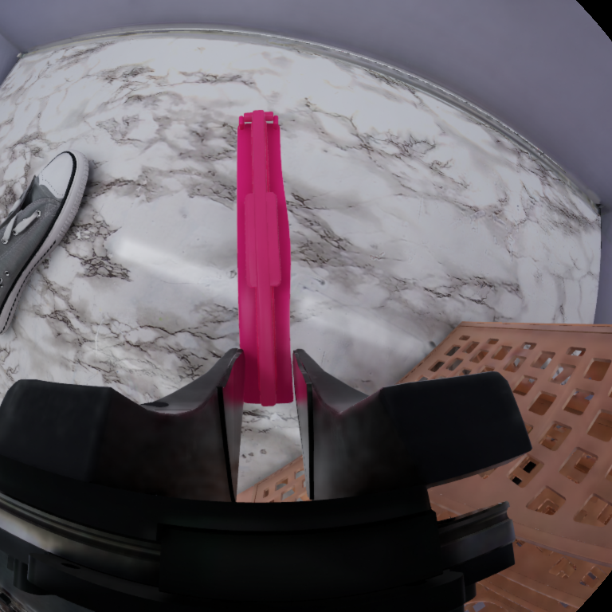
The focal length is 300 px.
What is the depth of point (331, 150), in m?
0.263
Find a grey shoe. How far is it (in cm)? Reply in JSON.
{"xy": [10, 270], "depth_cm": 23.9}
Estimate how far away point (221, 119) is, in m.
0.272
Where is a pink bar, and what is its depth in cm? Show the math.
Pixel: (255, 155)
Opposite edges: (237, 258), (290, 257)
Apparent size = sqrt((290 - 237)^2 + (258 - 257)^2) = 53 px
True size: about 2.7 cm
Distance from the camera = focal length * true size / apparent size = 300 * 2.7 / 53 = 15.3 cm
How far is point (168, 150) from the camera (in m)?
0.275
